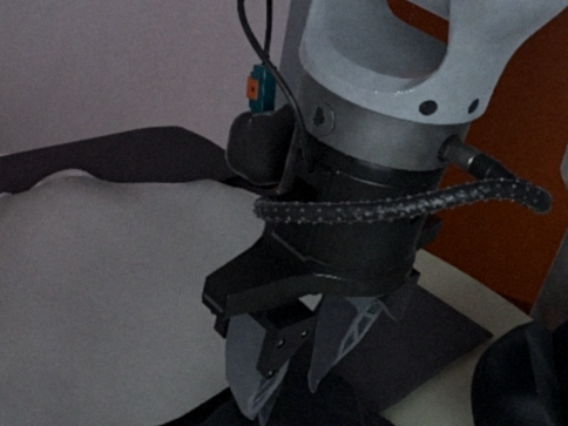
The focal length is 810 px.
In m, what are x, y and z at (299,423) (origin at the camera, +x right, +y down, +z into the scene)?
(0.009, 0.121, 0.459)

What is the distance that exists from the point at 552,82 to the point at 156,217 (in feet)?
4.635

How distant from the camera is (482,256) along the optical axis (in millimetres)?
2097

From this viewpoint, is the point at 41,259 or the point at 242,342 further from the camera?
the point at 41,259

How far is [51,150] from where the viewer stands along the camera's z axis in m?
0.752

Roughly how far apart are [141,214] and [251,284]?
1.093 feet

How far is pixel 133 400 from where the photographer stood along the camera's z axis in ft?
1.605

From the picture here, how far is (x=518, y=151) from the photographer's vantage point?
1944 mm

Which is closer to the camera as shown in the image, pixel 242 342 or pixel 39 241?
pixel 242 342

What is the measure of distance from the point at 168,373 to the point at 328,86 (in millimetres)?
265

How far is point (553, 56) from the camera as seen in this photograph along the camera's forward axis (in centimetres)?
183.0

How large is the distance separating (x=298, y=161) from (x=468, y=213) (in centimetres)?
176.9

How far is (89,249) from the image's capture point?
23.77 inches

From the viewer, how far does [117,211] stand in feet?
2.142

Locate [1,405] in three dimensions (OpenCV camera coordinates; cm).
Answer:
(-16.5, 11.3, 46.8)

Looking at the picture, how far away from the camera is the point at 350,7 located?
351 mm

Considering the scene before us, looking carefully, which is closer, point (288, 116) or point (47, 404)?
point (288, 116)
